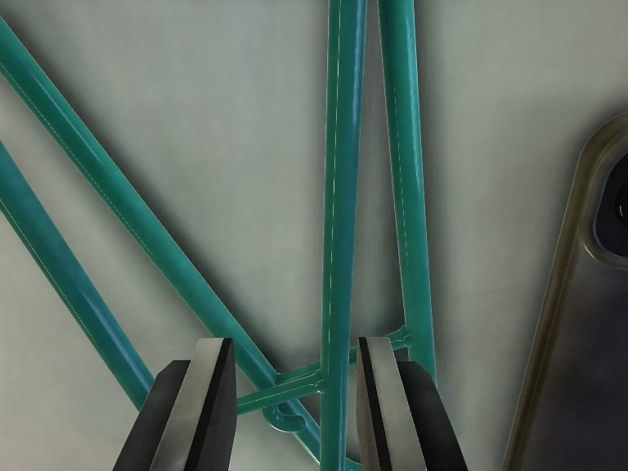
**From where this photo was taken, how far away is the spot at pixel (132,82)?**
145 mm

**Please identify which of the spot at pixel (199,446) and the spot at pixel (334,107) is nearest the camera.**
the spot at pixel (199,446)

**For the green hanger at (342,137) and the spot at pixel (282,368), whose distance to the camera is larger?**
the spot at pixel (282,368)

**What's the depth of the spot at pixel (518,91) in this frame?**
136 mm

**If I'm looking through this camera, how far away is the spot at pixel (145,195)?**
161 mm

**Tell me the distance from the viewpoint to the spot at pixel (578,77).**
133 mm

**How far from the spot at pixel (578,77) is the green hanger at (342,137)?**
63 mm

